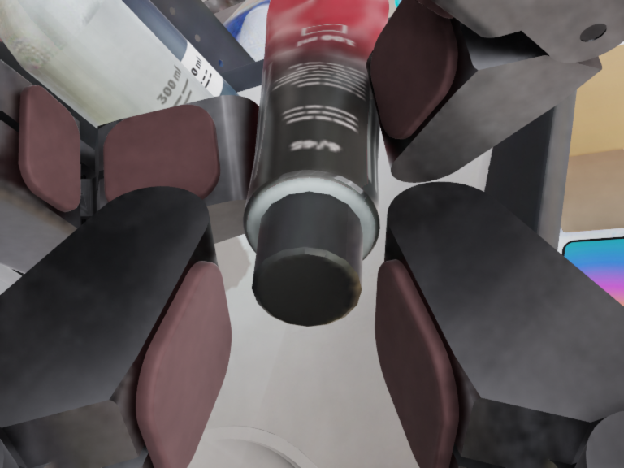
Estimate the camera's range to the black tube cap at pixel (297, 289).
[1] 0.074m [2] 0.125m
[2]
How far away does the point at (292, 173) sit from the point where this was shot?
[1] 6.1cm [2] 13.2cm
[2]
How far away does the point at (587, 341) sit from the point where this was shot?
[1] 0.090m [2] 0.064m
[1]
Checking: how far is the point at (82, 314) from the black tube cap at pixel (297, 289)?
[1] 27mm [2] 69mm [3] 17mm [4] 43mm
[4]
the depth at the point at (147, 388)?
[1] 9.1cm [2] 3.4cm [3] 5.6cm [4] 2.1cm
[1]
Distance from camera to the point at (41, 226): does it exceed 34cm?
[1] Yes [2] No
[2]
